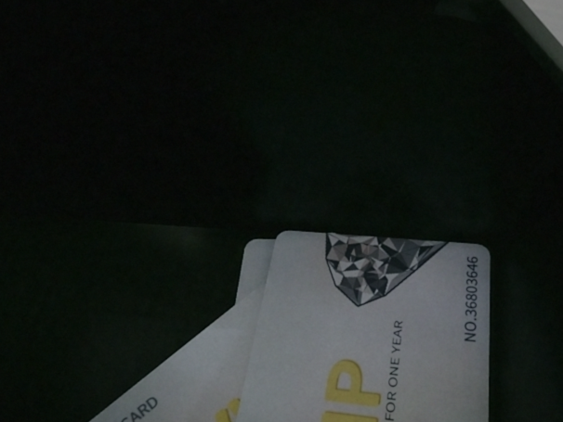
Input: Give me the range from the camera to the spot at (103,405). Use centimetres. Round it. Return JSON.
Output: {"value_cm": 16}
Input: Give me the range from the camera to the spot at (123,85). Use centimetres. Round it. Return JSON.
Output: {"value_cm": 14}
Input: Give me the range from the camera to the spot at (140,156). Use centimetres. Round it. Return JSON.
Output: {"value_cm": 16}
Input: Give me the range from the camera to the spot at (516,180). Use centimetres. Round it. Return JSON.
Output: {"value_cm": 14}
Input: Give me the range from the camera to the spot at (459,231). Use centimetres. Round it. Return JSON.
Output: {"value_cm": 16}
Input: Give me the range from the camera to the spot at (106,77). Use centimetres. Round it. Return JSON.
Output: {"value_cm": 14}
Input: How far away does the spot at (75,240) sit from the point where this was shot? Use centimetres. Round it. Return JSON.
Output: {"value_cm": 19}
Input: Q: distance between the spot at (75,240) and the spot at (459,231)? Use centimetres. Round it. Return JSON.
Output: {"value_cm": 11}
